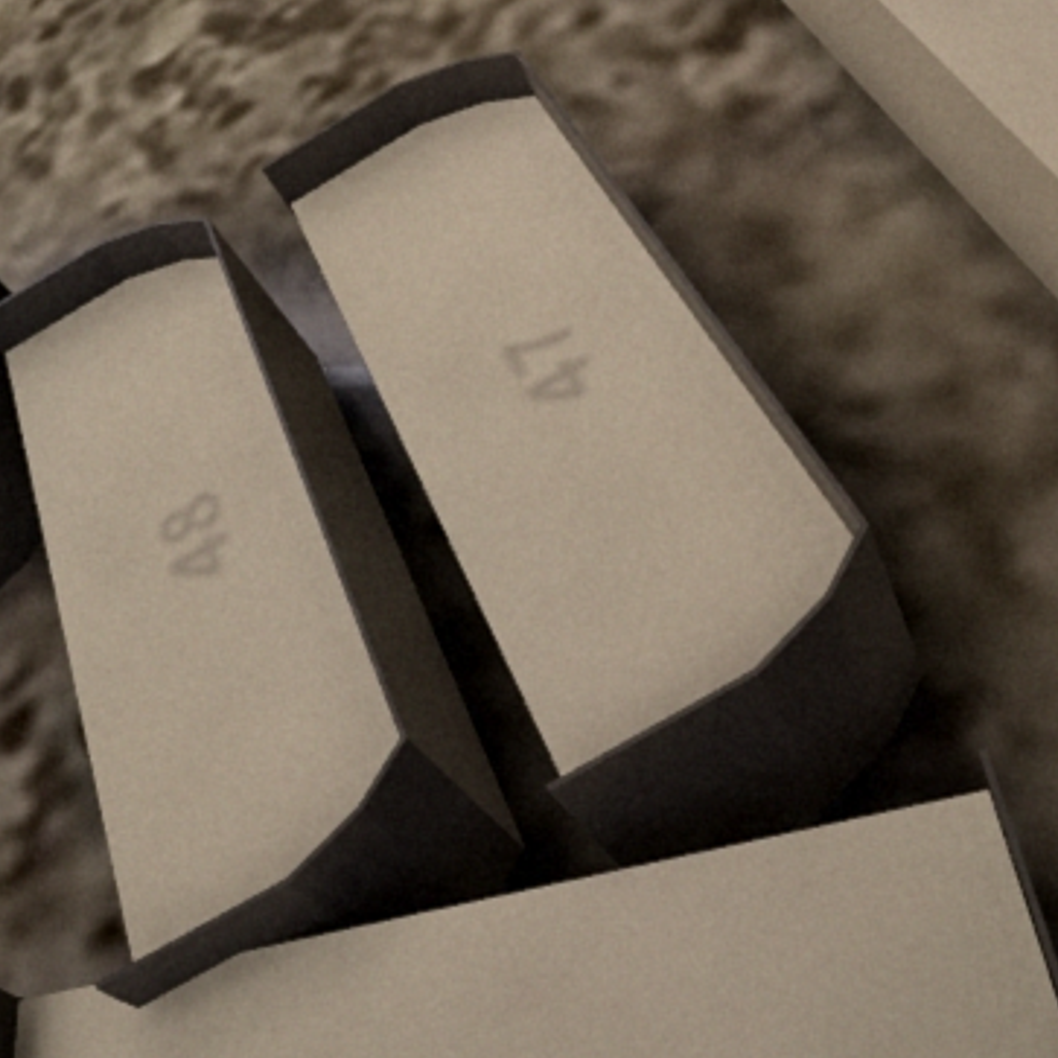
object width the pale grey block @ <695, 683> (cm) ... 2.6
